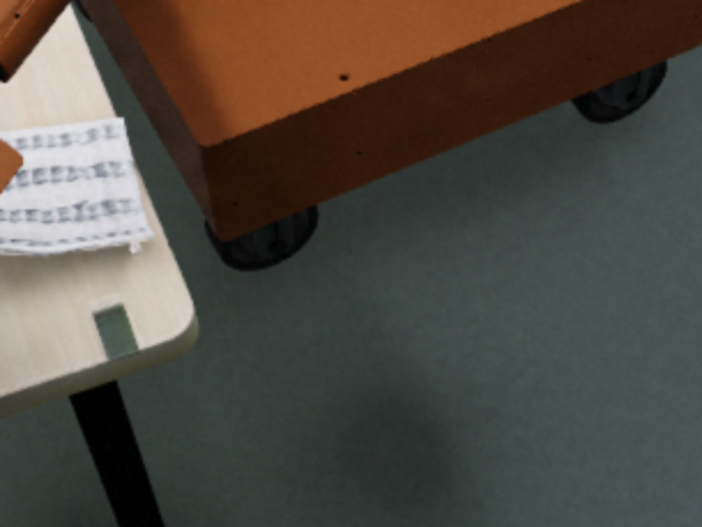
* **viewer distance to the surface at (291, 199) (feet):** 6
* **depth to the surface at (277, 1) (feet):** 6
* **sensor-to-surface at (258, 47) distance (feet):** 5
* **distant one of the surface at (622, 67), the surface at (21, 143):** surface at (622, 67)
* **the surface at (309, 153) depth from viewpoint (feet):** 5
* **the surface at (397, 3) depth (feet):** 6
